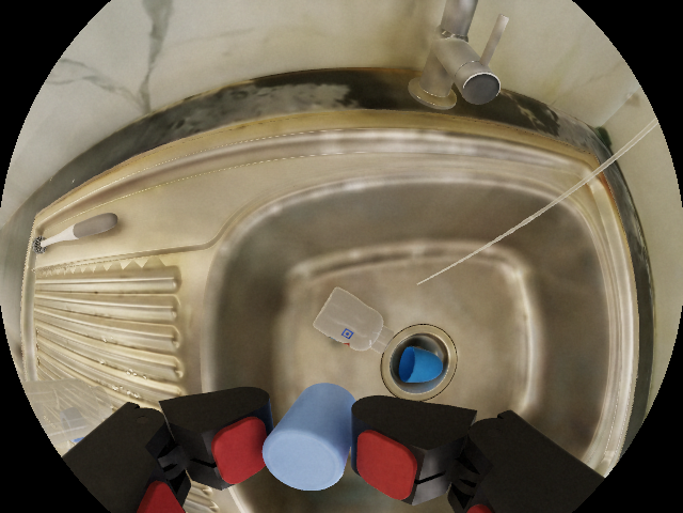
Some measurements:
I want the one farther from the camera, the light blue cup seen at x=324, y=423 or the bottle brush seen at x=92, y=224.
The bottle brush is deeper.
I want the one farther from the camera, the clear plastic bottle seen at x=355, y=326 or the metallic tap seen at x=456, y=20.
The clear plastic bottle is deeper.
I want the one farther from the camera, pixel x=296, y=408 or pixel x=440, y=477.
Pixel x=296, y=408 is deeper.
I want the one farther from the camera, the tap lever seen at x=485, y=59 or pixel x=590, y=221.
Pixel x=590, y=221 is deeper.
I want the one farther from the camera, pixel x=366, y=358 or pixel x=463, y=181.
Pixel x=366, y=358 is deeper.
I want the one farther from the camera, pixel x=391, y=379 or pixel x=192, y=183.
Pixel x=391, y=379 is deeper.
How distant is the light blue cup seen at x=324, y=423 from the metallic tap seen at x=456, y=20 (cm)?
It comes to 25.1 cm.
